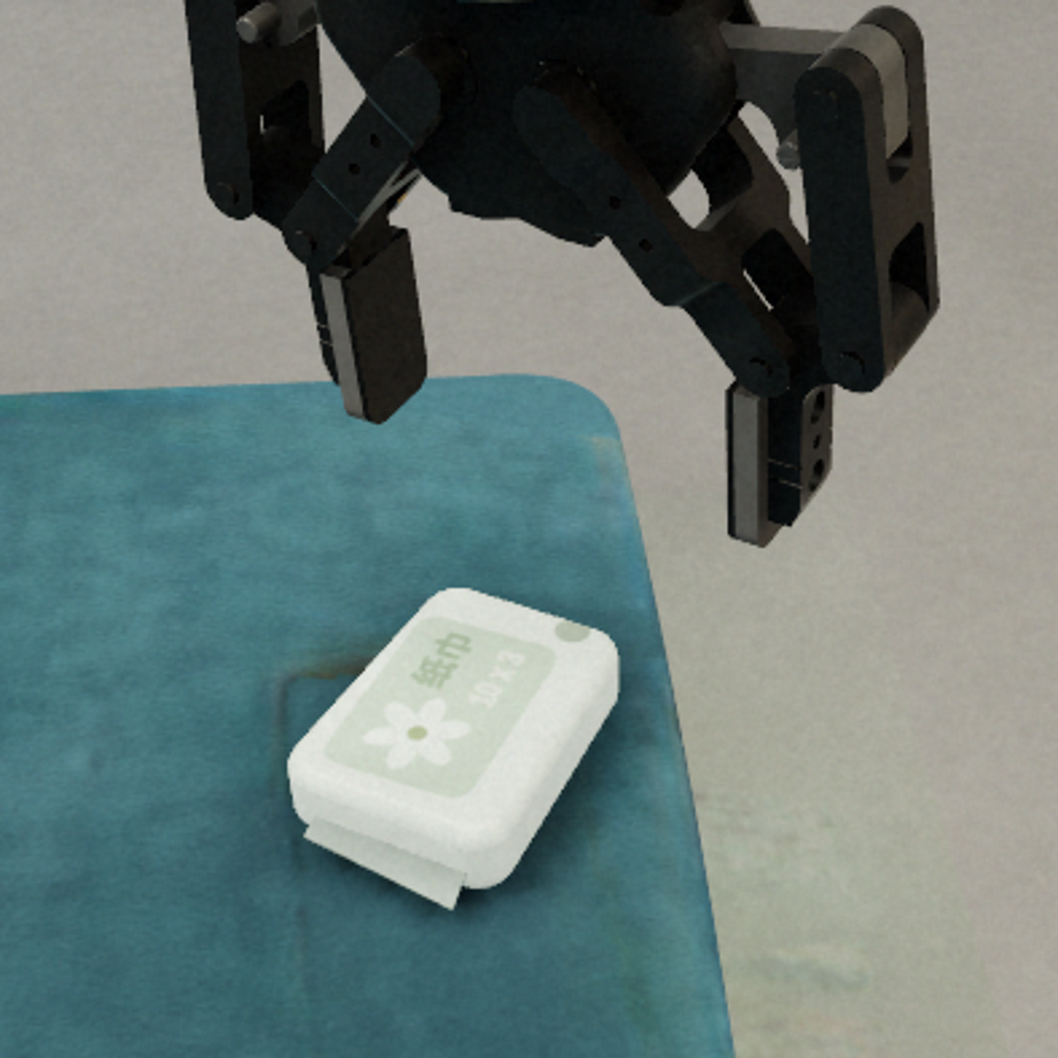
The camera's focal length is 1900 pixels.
(1) Would the small tissue pack at <476, 688> go between two walls 1 in apart?
A. No B. Yes
Solution: A
(2) How far off is the small tissue pack at <476, 688> from whoever took this picture?
A. 18 in B. 13 in
Solution: A
